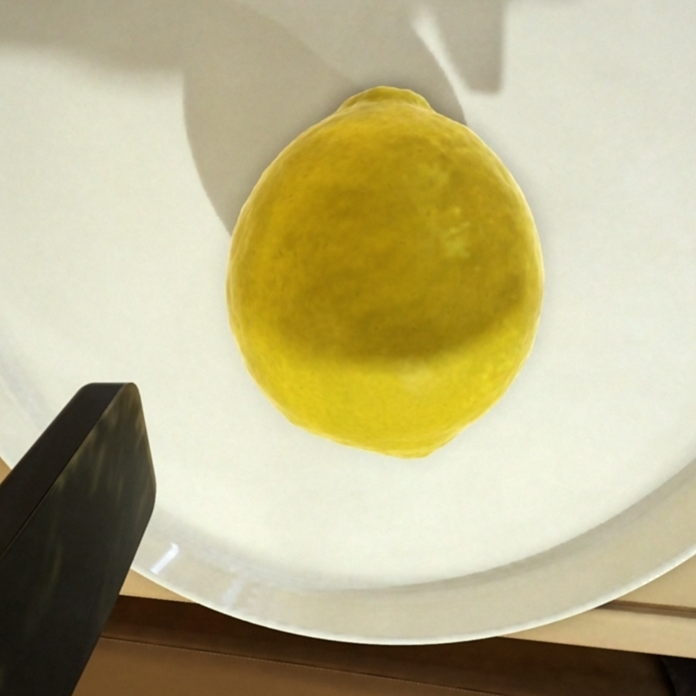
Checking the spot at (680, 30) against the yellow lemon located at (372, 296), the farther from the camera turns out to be the spot at (680, 30).
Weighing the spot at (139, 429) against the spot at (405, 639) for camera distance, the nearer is the spot at (139, 429).
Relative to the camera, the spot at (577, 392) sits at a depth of 6.5 in.
